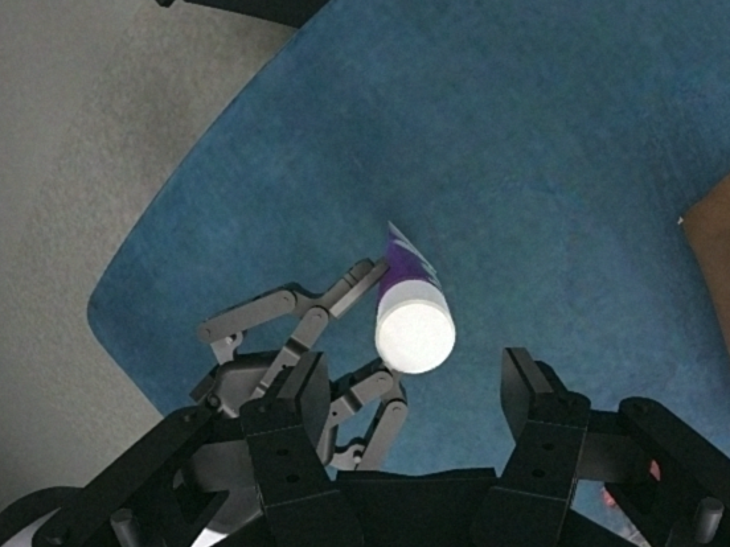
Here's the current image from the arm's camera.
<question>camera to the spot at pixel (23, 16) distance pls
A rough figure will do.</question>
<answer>124 cm</answer>
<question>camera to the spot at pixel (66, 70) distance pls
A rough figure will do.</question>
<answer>127 cm</answer>
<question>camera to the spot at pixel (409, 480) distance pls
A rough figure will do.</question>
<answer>8 cm</answer>
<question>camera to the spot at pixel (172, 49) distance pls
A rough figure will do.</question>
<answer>116 cm</answer>
